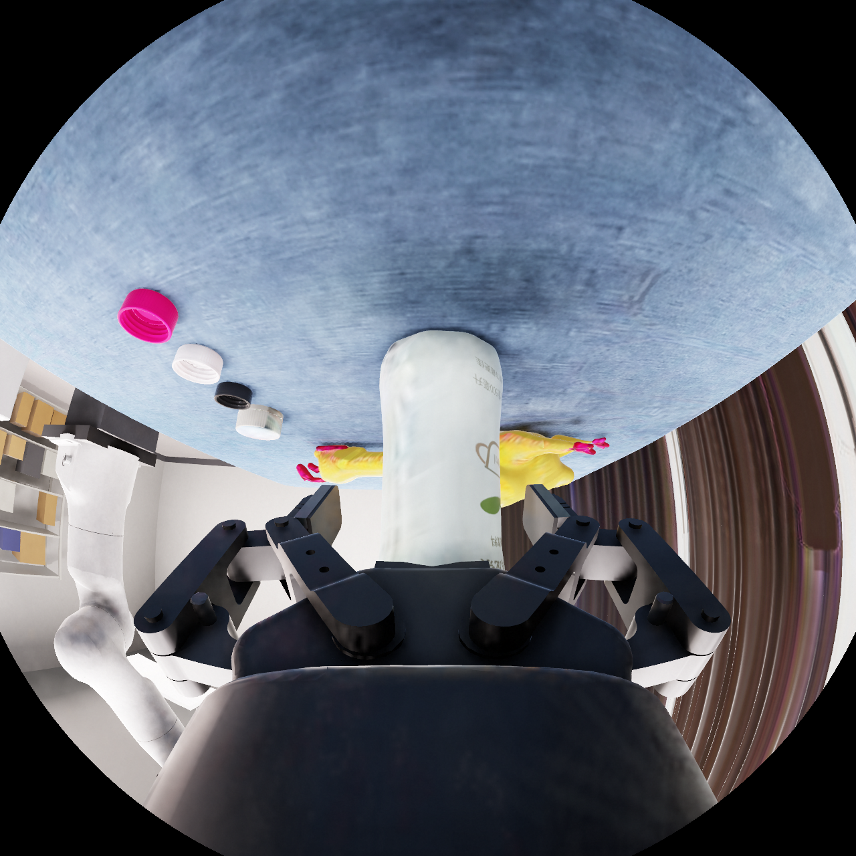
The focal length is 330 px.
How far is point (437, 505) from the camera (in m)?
0.12
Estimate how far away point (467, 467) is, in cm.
13.1
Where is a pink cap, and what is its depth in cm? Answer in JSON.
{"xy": [155, 323], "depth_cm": 12.3}
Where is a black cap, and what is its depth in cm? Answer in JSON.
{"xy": [232, 390], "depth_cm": 19.6}
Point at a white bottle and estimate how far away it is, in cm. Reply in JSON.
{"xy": [451, 491], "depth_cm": 12.7}
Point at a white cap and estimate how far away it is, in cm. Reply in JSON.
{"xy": [199, 368], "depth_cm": 17.4}
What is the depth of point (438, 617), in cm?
6.1
